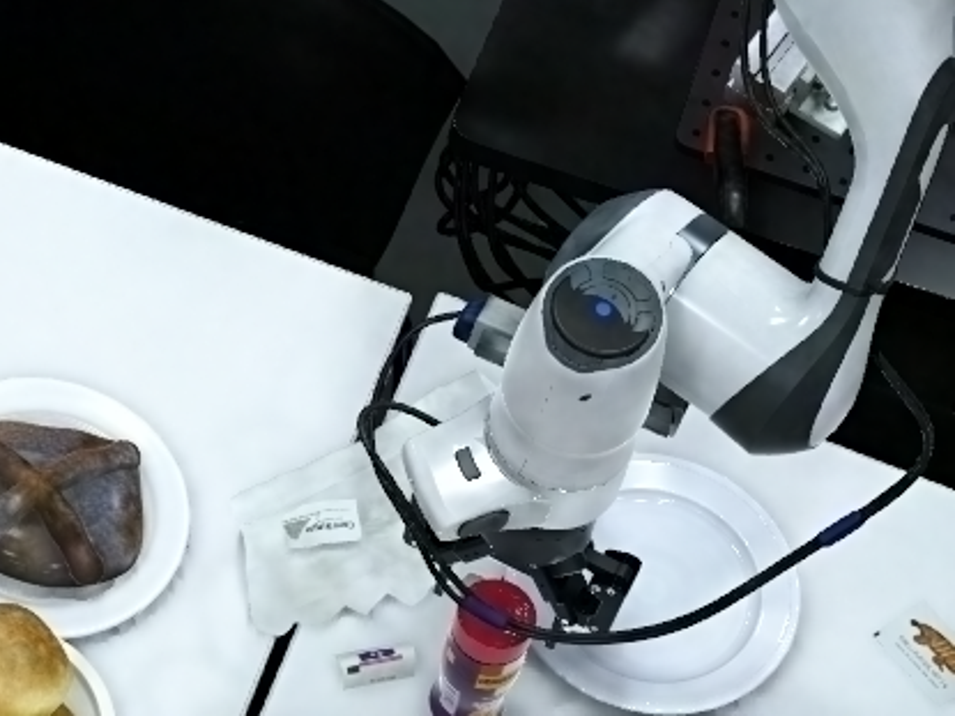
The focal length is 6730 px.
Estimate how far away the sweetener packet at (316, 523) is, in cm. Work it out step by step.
Physical span ≈ 4.9 cm
Edge pixels: (283, 528), (358, 518)
Span in pixels = √((358 − 283)² + (528 − 518)²) = 76 px
Depth = focal length × physical span ÷ span in pixels = 6730 × 4.9 ÷ 76 = 433.9 cm
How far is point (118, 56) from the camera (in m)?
4.599
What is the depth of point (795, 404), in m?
3.862
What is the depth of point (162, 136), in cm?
465.7
